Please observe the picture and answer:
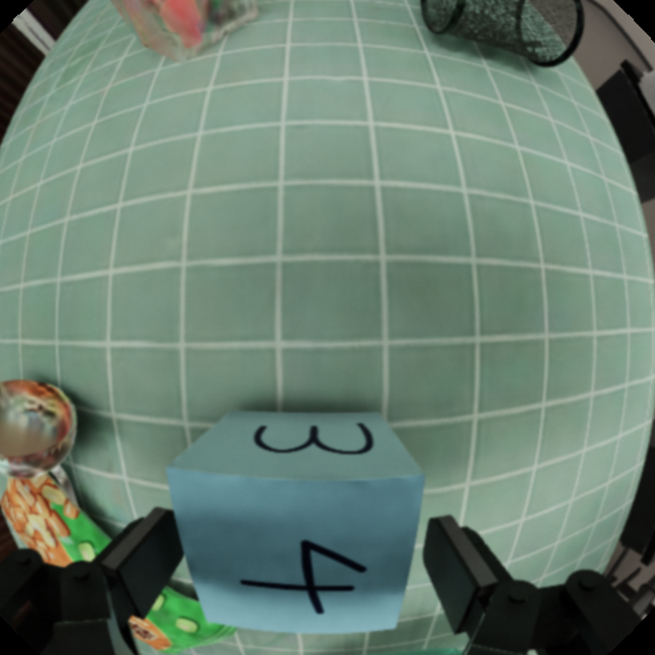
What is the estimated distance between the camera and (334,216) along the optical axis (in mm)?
133

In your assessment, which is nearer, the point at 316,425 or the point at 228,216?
the point at 316,425

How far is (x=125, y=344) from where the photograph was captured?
0.13 metres

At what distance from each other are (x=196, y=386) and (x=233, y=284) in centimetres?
5.2

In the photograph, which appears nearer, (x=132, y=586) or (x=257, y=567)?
(x=132, y=586)

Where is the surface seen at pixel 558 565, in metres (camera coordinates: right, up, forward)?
(0.186, -0.190, 0.134)

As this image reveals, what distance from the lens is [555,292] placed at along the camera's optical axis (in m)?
0.14

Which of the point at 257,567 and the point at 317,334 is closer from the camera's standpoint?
the point at 257,567

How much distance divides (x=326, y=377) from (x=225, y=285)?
0.06 metres

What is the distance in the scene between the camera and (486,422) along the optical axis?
0.438 feet

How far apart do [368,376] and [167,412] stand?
0.328ft

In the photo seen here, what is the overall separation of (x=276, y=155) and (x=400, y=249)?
79 mm

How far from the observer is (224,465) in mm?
72

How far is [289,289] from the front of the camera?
13.3 centimetres

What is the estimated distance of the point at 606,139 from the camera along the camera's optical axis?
140 mm

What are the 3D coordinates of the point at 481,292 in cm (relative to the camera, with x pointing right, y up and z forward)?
(7.6, 1.7, 13.4)

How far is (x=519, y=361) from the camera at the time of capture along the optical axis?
0.13m
